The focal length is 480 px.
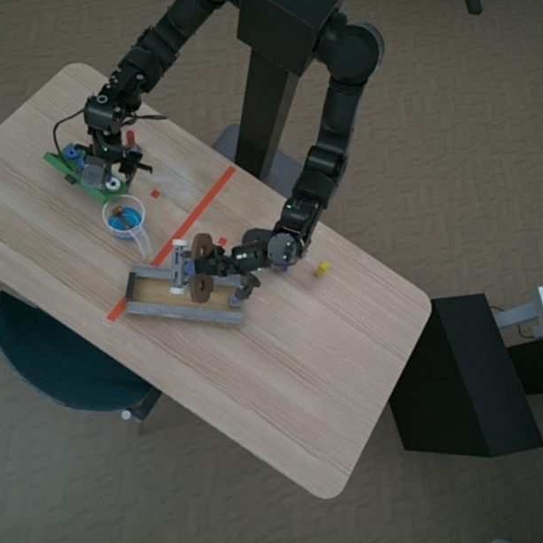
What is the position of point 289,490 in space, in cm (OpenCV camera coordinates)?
(6.7, 80.4, 177.7)

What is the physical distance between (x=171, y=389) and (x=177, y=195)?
481mm

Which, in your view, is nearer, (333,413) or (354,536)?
(333,413)

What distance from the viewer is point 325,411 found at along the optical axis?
1.137m

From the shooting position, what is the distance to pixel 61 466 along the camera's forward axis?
5.389 feet

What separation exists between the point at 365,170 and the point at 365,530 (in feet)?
4.994

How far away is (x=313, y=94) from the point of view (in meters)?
2.352

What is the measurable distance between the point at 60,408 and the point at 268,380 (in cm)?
95.5

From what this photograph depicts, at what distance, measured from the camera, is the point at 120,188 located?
1.163 m

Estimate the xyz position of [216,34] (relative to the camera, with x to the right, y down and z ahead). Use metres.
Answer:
(-0.267, -1.153, 2.337)

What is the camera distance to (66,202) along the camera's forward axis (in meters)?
1.156

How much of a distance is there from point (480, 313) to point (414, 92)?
143.2 centimetres

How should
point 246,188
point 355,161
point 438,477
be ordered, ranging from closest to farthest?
point 246,188
point 438,477
point 355,161

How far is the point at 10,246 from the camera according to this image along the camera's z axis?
109.6 cm

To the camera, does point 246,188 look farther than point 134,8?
No

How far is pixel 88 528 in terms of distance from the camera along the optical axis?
1606 mm

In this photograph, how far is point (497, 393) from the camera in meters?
1.467
